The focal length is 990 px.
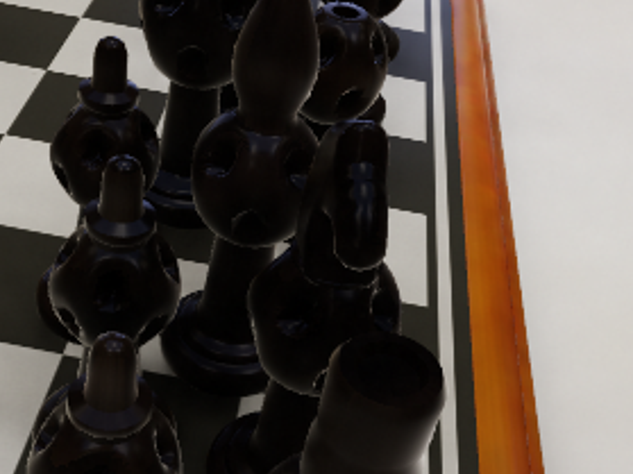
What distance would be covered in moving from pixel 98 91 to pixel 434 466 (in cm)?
10.2

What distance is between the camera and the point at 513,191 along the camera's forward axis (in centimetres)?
32.2

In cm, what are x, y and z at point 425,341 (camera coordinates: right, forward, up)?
(2.6, 23.7, -2.5)

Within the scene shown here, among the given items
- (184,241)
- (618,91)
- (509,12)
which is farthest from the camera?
(509,12)

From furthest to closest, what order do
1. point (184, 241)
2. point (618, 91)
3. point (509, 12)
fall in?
point (509, 12)
point (618, 91)
point (184, 241)

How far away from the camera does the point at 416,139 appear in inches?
12.25

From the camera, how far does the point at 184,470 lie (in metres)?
0.19

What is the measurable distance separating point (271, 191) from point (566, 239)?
149 mm

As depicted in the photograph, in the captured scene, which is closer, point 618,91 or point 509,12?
point 618,91

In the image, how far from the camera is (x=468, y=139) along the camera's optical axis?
316mm

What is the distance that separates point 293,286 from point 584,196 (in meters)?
0.19

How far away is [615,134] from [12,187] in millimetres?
217

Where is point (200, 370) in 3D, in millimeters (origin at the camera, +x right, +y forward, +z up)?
(-24, 207, -28)

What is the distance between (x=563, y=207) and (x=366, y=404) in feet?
0.74

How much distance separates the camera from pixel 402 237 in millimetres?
269

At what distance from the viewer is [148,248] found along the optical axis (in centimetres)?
16.2

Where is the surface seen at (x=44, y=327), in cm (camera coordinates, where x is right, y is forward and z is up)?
(-6.1, 21.7, -2.0)

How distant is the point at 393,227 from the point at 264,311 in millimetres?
117

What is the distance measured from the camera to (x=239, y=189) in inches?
7.13

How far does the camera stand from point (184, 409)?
0.21 m

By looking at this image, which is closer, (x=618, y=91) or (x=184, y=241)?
(x=184, y=241)

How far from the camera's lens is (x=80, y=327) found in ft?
0.53
